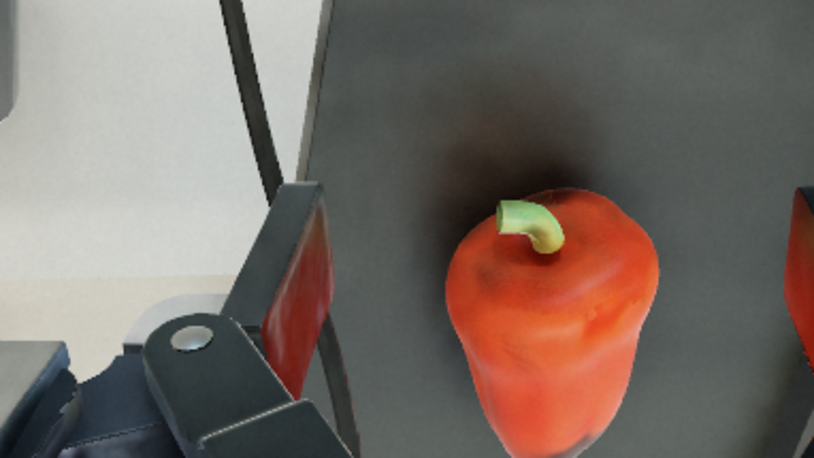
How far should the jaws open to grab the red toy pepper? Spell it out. forty-eight millimetres
